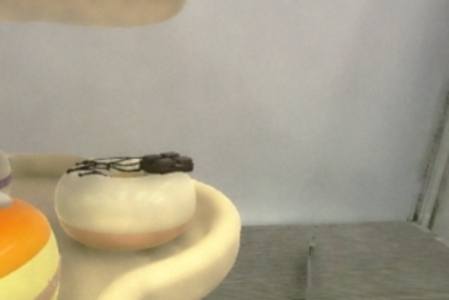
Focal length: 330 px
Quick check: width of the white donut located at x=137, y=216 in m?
Approx. 0.063 metres
